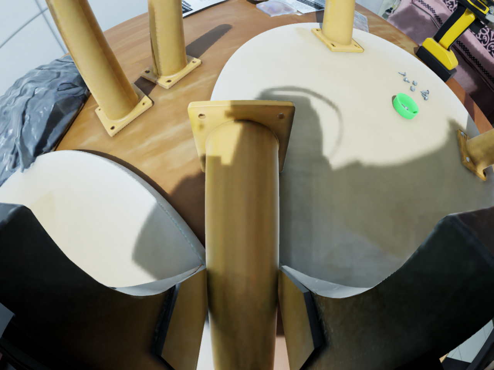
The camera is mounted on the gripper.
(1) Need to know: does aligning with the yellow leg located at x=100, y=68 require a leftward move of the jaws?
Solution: yes
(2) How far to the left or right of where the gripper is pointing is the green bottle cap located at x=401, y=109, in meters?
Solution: right 0.176m
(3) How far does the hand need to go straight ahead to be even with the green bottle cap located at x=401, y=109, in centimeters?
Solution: 12.5cm
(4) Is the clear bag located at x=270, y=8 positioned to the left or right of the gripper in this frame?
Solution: right
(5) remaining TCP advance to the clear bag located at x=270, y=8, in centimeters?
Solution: 33.8cm
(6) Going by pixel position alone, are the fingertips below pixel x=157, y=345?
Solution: no
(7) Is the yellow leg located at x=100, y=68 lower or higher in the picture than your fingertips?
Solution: higher
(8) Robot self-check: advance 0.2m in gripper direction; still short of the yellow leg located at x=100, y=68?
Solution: no
